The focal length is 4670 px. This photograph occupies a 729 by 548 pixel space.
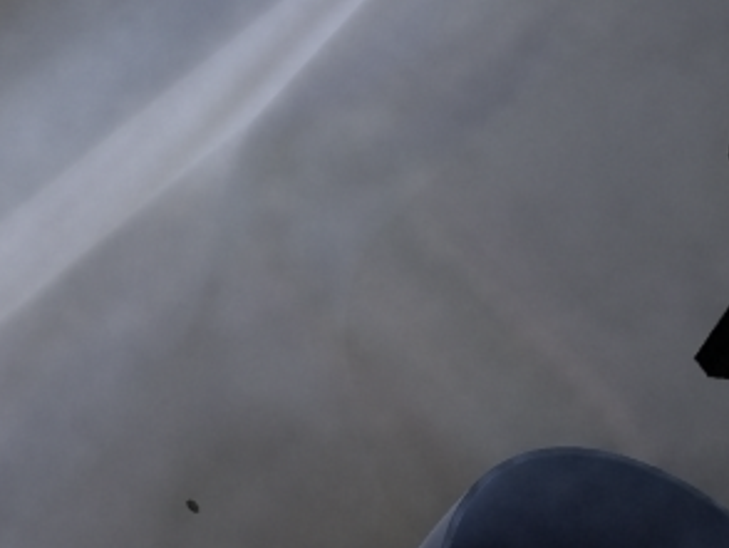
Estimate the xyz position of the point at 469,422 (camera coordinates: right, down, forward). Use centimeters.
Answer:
(3.0, 4.2, 131.7)

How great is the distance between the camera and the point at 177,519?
123.2cm

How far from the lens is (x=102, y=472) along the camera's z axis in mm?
1221

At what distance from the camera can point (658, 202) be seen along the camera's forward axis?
129.5 centimetres

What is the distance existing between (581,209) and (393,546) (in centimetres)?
10.8

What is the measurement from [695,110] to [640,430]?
0.097 m

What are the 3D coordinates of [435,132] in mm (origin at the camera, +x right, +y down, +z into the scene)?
(20, -40, 1309)

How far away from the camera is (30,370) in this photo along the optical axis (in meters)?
1.202

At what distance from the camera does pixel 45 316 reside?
3.939 ft

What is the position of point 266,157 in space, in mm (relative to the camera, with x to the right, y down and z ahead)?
(-27, -33, 1302)

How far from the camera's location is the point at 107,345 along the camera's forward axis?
48.80 inches

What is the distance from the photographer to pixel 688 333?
4.279 feet

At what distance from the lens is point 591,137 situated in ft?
4.249

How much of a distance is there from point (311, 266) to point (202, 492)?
0.095 meters

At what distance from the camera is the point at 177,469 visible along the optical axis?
4.079 feet
